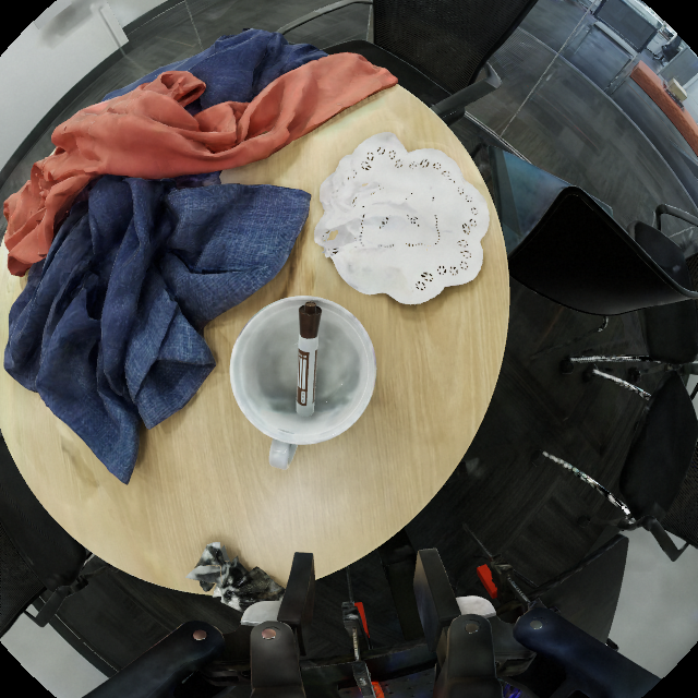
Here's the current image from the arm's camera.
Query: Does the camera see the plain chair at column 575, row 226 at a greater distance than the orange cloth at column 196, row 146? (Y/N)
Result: Y
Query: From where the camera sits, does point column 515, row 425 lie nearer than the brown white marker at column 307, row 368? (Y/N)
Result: N
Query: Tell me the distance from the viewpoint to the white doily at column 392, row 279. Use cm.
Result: 34.2 cm
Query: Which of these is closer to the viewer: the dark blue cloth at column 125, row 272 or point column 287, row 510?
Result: the dark blue cloth at column 125, row 272
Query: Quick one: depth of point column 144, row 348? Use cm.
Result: 29.1 cm
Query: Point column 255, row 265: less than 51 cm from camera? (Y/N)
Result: Y
